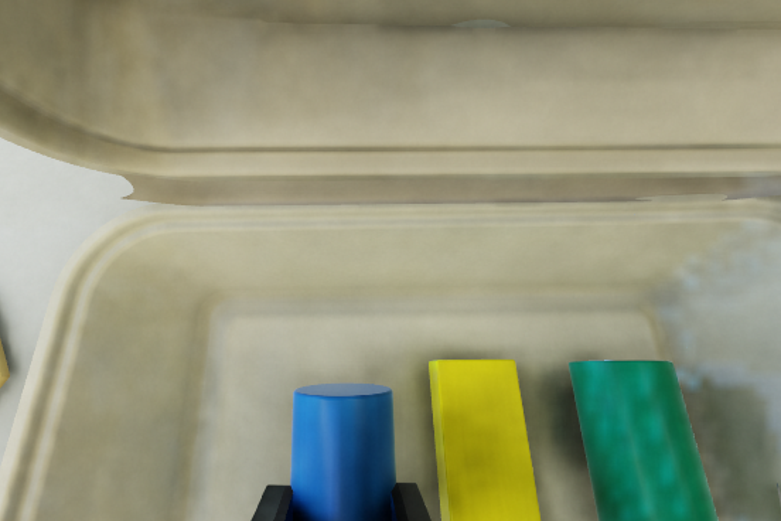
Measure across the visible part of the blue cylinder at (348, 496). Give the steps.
Actual span ≈ 2.3 cm
Opposite edges: (293, 496), (390, 497)
Span in pixels = sqrt((390 - 293)^2 + (497 - 496)^2) = 97 px
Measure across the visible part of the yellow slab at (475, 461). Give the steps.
Actual span ≈ 2.9 cm
Opposite edges: (437, 465), (530, 457)
Span in pixels = sqrt((530 - 437)^2 + (465 - 457)^2) = 93 px
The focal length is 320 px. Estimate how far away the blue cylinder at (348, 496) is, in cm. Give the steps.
Depth = focal length * actual span / span in pixels = 320 * 2.3 / 97 = 7.6 cm
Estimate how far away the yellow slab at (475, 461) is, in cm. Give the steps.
Depth = focal length * actual span / span in pixels = 320 * 2.9 / 93 = 10.0 cm
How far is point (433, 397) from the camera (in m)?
0.113
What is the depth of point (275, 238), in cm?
10.5
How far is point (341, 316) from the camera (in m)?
0.127
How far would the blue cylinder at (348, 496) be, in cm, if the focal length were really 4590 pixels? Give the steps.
Depth = focal length * actual span / span in pixels = 4590 * 2.3 / 97 = 108.8 cm
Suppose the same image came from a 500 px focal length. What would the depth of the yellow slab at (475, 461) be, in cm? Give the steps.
Depth = focal length * actual span / span in pixels = 500 * 2.9 / 93 = 15.6 cm
